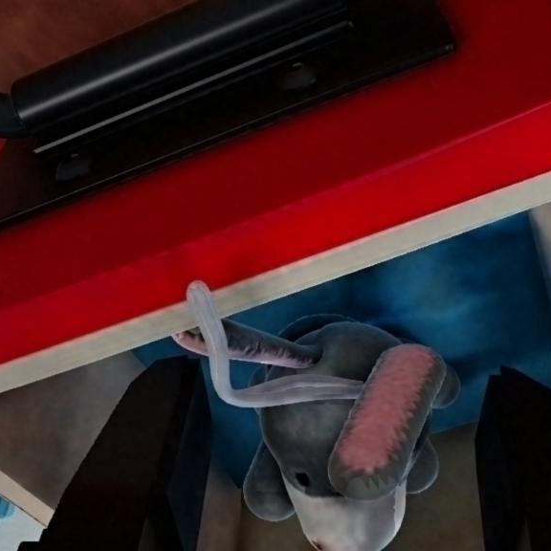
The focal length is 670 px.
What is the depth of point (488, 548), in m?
0.115
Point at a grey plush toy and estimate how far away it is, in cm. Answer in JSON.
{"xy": [340, 450], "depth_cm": 9.2}
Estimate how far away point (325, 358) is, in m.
0.119
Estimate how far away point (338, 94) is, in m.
0.095
